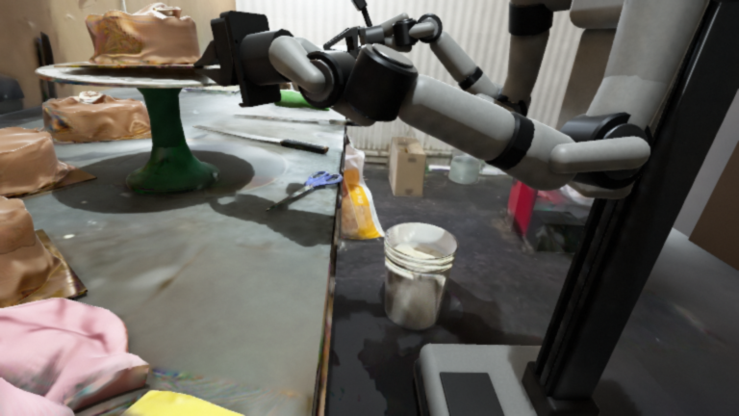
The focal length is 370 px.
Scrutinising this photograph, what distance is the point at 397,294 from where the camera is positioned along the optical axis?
4.855 ft

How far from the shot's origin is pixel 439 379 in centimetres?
107.5

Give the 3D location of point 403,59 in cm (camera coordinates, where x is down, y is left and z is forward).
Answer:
(-15.0, -3.4, 36.8)

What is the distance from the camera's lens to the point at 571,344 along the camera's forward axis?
867 millimetres

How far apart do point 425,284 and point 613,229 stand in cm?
77.7

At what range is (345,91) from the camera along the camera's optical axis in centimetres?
37.8

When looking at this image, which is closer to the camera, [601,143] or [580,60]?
[601,143]

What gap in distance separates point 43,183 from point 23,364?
409mm

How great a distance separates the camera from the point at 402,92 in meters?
0.365

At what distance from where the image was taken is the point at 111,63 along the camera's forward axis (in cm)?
46.6

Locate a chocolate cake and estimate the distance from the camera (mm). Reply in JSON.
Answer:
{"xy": [153, 26], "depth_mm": 464}

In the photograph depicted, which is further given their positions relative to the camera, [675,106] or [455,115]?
[675,106]

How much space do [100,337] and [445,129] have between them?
14.05 inches

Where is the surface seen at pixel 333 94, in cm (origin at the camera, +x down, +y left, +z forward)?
(-11.9, 3.8, 38.3)

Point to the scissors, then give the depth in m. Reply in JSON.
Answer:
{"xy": [323, 179], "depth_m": 0.628}

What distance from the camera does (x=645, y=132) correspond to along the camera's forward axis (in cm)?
41.6

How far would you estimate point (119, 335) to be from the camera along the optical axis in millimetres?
290

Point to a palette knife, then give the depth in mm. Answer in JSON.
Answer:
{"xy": [321, 148], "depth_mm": 773}

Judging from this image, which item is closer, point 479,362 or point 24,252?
point 24,252

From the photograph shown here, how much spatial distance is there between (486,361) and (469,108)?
39.39 inches
